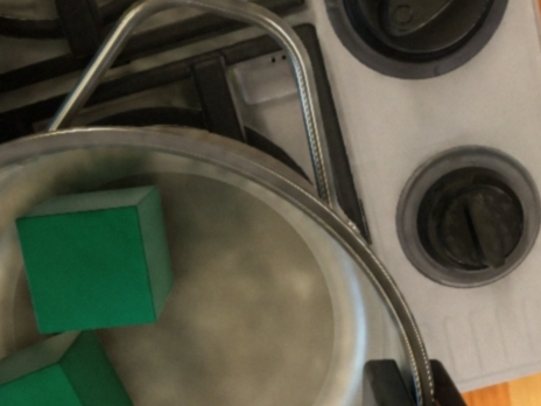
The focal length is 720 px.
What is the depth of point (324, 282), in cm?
20.4
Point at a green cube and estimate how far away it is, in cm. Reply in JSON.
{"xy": [117, 274], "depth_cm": 17.1}
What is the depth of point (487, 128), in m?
0.244
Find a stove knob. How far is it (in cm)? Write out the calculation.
Position in the image: (470, 239)
Edge pixels: (416, 219), (524, 219)
Apparent size = 524 - 416 = 108 px
True size: about 3.6 cm
Distance = focal length * true size / apparent size = 720 * 3.6 / 108 = 24.0 cm
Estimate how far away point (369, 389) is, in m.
0.158
